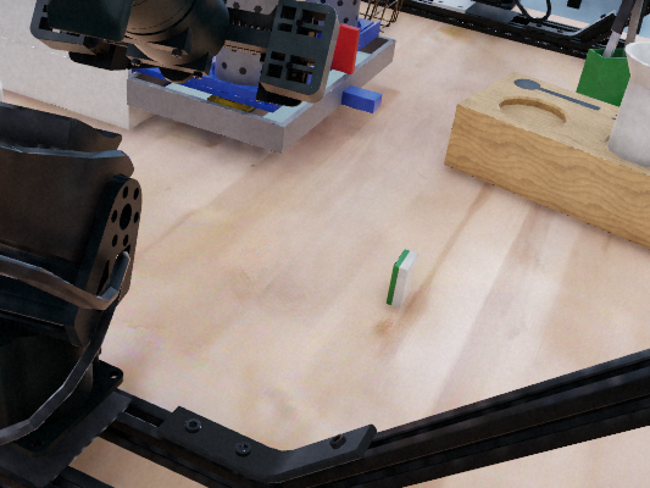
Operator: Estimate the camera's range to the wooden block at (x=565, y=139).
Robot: 0.684 m
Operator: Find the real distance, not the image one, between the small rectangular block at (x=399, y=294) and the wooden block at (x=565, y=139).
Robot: 0.237 m
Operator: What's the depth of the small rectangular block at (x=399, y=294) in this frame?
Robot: 0.556 m
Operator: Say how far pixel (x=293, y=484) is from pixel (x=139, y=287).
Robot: 0.216 m
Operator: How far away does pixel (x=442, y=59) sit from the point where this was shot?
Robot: 1.008 m
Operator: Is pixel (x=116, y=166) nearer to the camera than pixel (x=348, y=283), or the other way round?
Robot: pixel (x=116, y=166)
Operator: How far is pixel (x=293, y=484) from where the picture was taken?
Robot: 0.387 m
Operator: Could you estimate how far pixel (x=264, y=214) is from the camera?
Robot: 0.648 m
